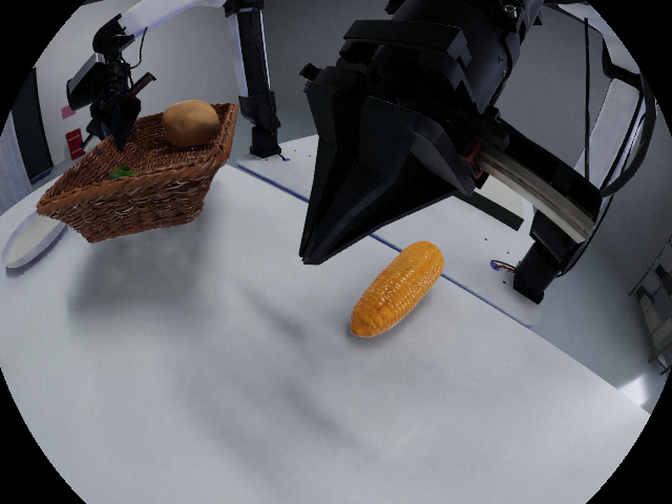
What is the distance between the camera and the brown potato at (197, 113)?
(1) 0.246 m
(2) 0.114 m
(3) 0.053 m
(1)

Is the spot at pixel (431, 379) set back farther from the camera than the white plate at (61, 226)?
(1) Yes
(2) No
(2)

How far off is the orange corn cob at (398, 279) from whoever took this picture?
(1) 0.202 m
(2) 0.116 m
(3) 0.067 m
(1)

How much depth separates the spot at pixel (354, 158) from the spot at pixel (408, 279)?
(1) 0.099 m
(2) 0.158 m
(1)

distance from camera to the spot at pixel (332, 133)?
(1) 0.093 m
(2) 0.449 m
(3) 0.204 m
(1)

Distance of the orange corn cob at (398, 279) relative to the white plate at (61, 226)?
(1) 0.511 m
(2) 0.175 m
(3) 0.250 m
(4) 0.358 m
(1)

